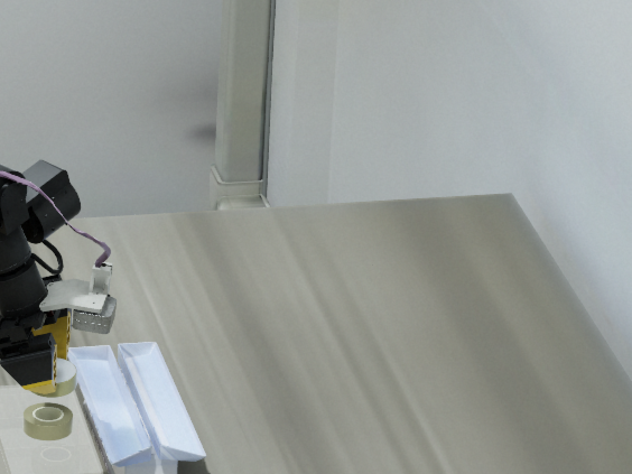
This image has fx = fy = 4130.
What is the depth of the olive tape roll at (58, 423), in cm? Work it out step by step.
Real size ~ 5.5 cm
Edge pixels: (22, 421), (72, 421)
Size in the image = 72 - 22 = 50 px
Distance from the camera = focal length * real size / size in the image = 4130 * 5.5 / 50 = 454.3 cm
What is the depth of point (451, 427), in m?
4.670
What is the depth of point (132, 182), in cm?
646.1
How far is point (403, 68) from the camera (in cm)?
579.6
